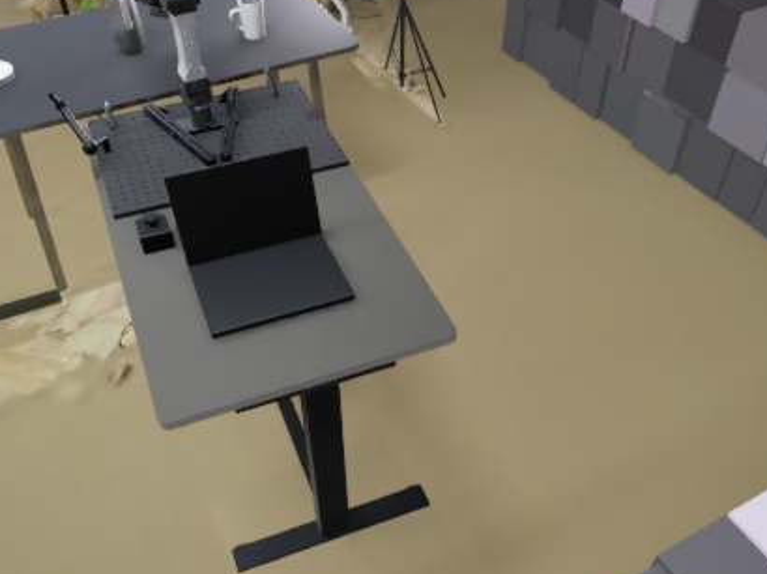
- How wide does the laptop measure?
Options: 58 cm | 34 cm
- 34 cm
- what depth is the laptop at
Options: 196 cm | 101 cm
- 196 cm
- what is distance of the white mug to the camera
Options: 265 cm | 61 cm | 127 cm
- 265 cm
